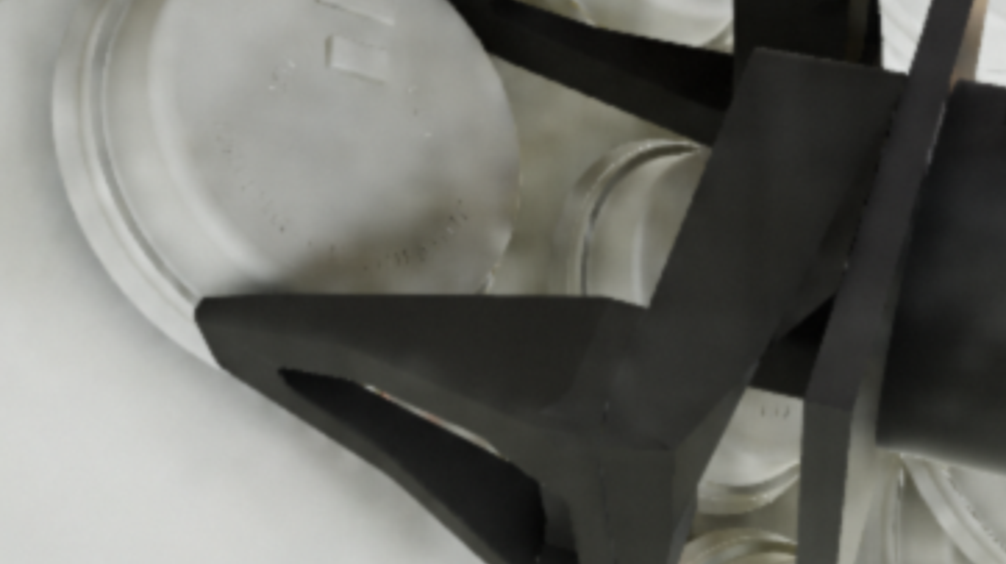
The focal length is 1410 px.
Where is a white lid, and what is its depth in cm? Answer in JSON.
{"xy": [165, 90], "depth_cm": 20.9}
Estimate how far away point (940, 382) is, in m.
0.19
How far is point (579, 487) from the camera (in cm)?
17.2
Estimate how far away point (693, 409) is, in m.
0.17
